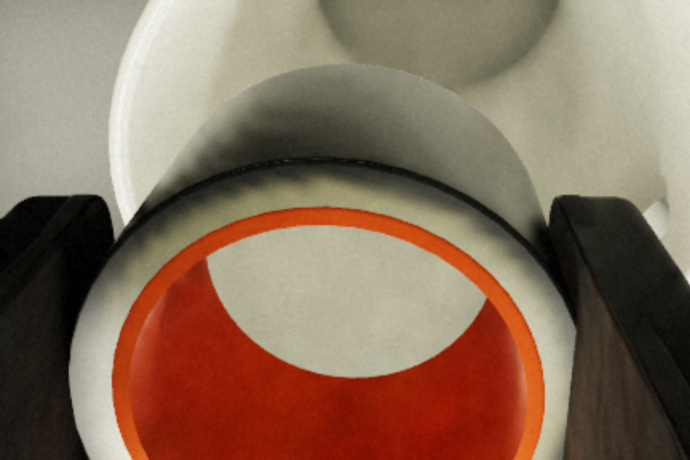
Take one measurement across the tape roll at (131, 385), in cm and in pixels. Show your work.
Actual size ≈ 2.9 cm
Opposite edges: (101, 261), (558, 261)
Size in pixels = 558 - 101 = 457 px
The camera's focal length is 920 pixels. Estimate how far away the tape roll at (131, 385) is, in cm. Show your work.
Depth = focal length · actual size / size in pixels = 920 · 2.9 / 457 = 5.8 cm
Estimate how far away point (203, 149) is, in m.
0.065
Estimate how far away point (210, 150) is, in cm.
6.3
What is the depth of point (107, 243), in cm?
7.1
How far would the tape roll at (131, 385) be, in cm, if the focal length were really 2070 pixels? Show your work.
Depth = focal length · actual size / size in pixels = 2070 · 2.9 / 457 = 13.1 cm
